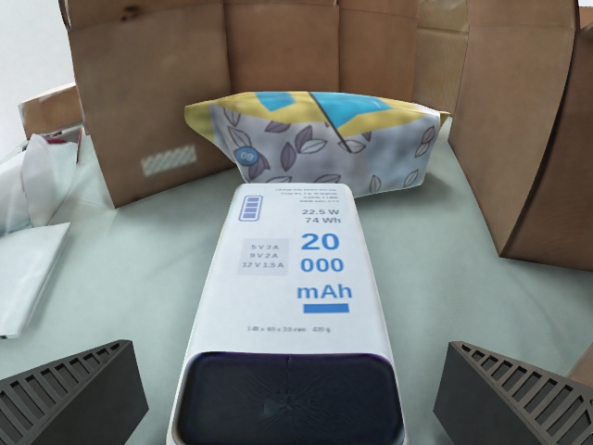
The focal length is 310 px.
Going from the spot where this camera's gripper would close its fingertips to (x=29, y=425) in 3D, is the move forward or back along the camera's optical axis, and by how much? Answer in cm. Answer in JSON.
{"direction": "back", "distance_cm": 6.1}

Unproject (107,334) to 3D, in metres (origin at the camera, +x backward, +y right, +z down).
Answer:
(-0.118, -0.089, 0.053)

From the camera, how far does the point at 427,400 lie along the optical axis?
9.6 cm

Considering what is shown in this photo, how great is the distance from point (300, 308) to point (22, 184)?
235 millimetres

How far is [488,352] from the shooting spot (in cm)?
6.8

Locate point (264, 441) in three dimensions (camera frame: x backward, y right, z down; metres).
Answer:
(-0.064, -0.008, 0.056)

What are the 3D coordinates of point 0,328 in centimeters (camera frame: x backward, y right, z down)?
(-9.8, -15.4, 5.5)

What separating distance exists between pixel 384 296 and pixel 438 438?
7.3 cm

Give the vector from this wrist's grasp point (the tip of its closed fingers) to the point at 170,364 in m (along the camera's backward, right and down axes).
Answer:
(-0.013, -0.050, 0.012)

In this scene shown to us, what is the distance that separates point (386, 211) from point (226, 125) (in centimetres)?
12.0

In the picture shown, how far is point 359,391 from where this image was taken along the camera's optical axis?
7.5 centimetres

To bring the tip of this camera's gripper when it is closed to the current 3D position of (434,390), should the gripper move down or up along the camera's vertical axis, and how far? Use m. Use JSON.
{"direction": "down", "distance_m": 0.019}

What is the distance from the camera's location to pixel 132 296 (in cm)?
13.8

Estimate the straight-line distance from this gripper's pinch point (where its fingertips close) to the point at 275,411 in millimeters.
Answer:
26

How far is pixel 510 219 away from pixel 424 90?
38.2 centimetres

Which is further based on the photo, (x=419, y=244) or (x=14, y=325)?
(x=419, y=244)

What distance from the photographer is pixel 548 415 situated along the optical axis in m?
0.040

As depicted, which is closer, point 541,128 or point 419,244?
point 541,128

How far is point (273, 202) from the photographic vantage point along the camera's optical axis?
15.6cm

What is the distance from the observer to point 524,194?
137mm

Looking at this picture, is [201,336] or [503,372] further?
[201,336]

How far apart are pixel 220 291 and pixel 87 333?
3.11 inches

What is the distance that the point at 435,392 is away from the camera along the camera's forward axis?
0.098 m

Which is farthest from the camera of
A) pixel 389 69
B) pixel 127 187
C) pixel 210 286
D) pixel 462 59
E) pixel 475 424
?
pixel 462 59

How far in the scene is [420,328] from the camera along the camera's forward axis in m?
0.124

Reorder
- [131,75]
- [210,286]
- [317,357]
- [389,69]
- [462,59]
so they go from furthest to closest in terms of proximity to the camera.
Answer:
[462,59] > [389,69] > [131,75] > [210,286] > [317,357]

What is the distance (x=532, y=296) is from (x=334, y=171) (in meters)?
0.143
